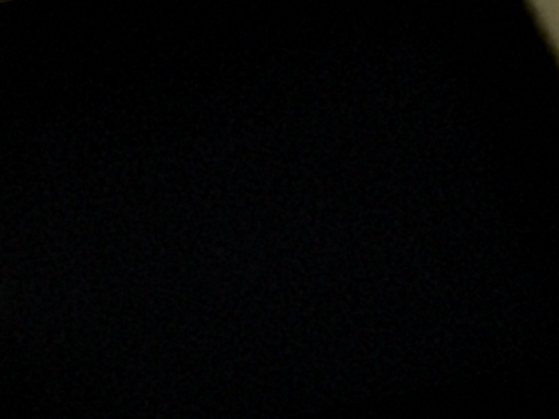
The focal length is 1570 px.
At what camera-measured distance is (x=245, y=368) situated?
0.742 metres

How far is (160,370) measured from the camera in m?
0.743

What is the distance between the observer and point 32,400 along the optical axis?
2.409 feet

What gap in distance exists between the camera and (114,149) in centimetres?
83.0

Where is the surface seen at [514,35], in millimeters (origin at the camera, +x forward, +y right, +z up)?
(872, 129, 96)

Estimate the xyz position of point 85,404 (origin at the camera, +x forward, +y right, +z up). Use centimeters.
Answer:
(73.2, -9.1, -9.1)

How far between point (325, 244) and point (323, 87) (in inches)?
4.19

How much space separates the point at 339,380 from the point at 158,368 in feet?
0.280

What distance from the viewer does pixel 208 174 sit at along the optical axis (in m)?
0.817

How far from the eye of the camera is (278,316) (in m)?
0.760

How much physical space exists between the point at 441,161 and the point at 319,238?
0.263 feet

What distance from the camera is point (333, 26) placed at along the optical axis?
881 mm

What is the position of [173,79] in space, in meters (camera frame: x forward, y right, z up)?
(0.860, -0.058, 0.071)

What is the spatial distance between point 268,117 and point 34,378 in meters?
0.197

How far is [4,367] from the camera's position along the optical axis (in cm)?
74.6

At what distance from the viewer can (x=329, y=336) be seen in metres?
0.752
